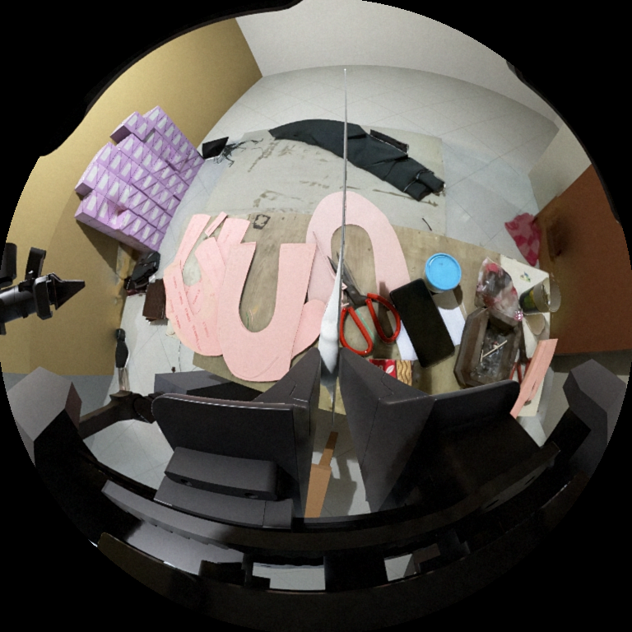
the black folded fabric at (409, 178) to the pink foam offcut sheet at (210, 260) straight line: 117 cm
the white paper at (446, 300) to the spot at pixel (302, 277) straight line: 30 cm
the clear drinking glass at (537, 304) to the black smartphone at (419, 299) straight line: 27 cm
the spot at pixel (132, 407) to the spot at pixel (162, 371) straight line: 108 cm
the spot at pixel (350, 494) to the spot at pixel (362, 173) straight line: 184 cm
